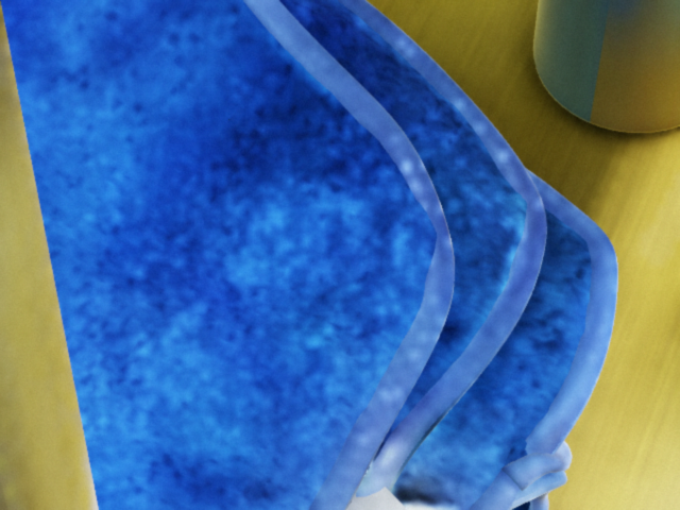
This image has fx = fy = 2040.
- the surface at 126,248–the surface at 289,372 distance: 4.5 centimetres.
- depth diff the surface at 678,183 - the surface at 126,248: 9.3 centimetres.
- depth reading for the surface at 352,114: 46.8 centimetres.
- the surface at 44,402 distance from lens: 16.9 centimetres.
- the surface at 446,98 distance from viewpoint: 49.2 centimetres.
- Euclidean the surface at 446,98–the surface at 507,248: 4.6 centimetres.
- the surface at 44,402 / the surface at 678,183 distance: 38.3 centimetres.
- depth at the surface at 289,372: 43.4 centimetres.
